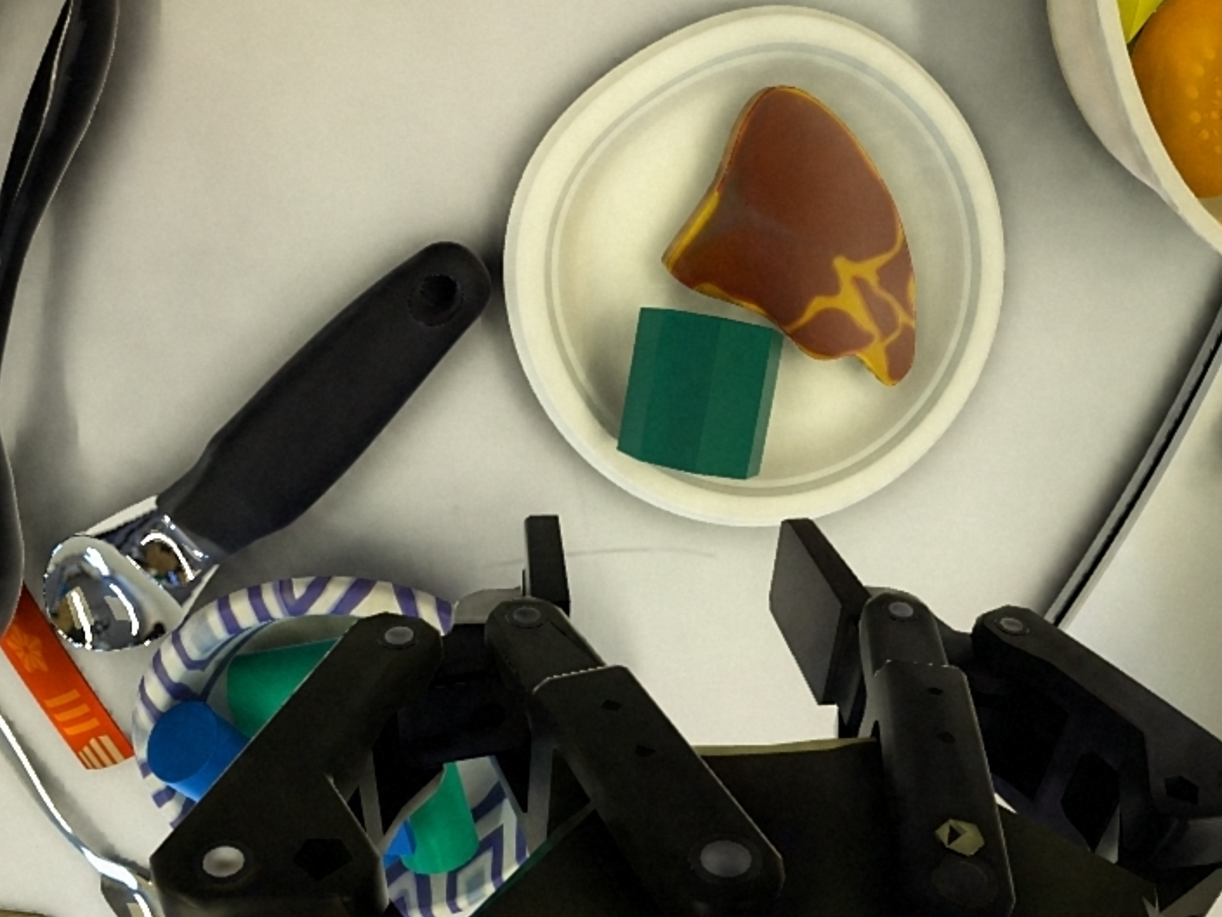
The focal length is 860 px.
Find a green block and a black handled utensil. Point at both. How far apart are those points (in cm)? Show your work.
Green block: at (716, 398), depth ≈ 20.7 cm
Black handled utensil: at (240, 494), depth ≈ 23.7 cm
Gap in the image plane ≈ 13.0 cm
Depth gap = 23.7 - 20.7 = 3.0 cm
Total distance = √(gap in the image plane² + depth gap²) = √(13.0² + 3.0²) = 13.3 cm
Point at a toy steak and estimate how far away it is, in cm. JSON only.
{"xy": [809, 264], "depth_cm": 22.3}
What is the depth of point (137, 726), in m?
0.258
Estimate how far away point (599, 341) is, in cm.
24.2
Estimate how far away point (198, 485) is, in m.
0.238
